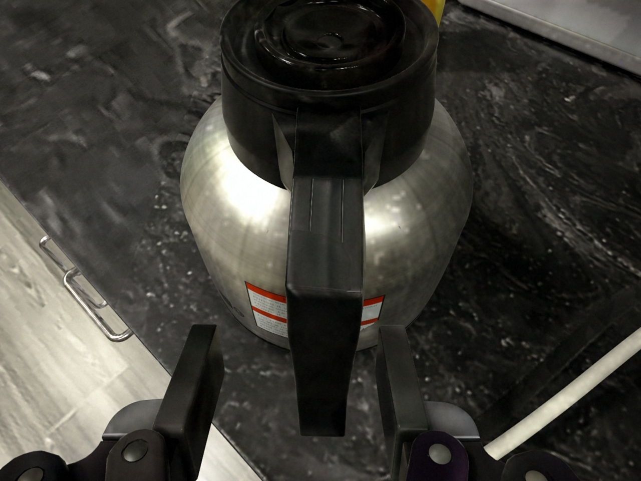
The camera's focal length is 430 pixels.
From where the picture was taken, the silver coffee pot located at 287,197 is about 19 centimeters away.
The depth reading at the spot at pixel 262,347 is 28 centimeters.
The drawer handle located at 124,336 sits 41 centimeters from the camera.
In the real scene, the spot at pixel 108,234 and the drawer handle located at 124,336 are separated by 13 centimeters, point to point.
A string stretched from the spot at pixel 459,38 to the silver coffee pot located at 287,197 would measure 39 centimeters.
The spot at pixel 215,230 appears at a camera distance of 20 centimeters.
